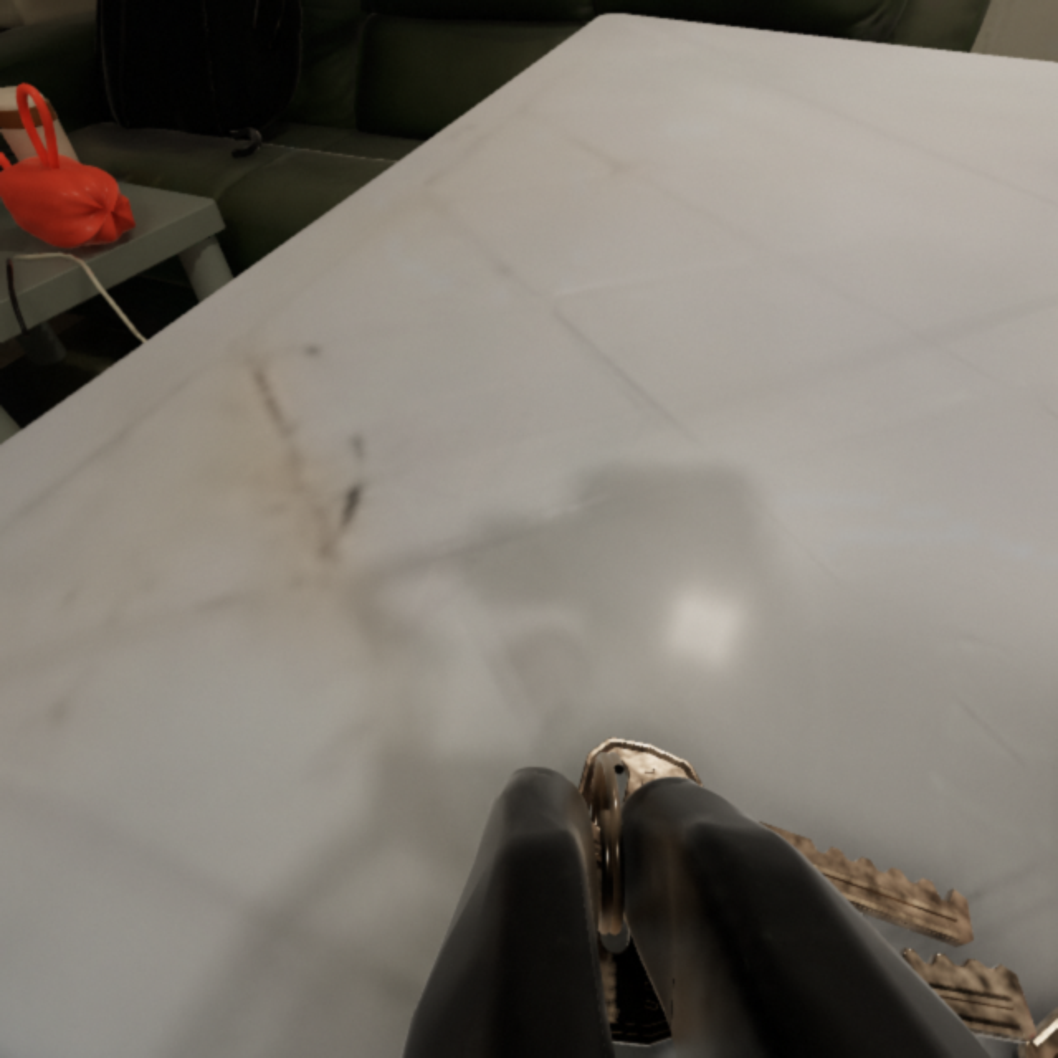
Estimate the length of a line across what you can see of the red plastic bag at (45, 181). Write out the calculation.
Actual size: about 12.1 cm
Opposite edges: (10, 212), (73, 158)
Size in the image = sqrt((73 - 10)^2 + (212 - 158)^2) = 83 px
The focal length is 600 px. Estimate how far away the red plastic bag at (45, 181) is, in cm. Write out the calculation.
Depth = focal length * actual size / size in the image = 600 * 12.1 / 83 = 87.5 cm
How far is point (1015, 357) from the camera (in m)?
0.222
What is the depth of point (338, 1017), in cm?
9.9
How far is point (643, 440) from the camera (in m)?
0.192
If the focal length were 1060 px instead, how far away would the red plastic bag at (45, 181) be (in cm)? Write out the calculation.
Depth = focal length * actual size / size in the image = 1060 * 12.1 / 83 = 154.5 cm
